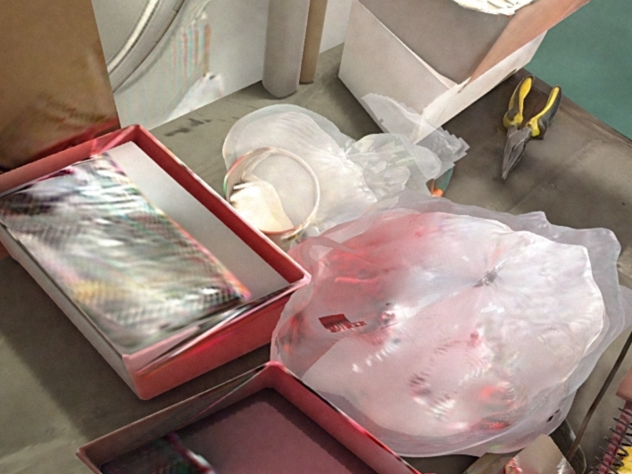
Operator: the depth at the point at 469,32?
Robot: approximately 58.3 cm
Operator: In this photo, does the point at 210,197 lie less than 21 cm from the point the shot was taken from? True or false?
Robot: false
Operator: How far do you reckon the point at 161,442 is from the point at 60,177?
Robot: approximately 26.0 cm
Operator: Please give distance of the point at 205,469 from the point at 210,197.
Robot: approximately 23.5 cm
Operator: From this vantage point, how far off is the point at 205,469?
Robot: approximately 42.9 cm
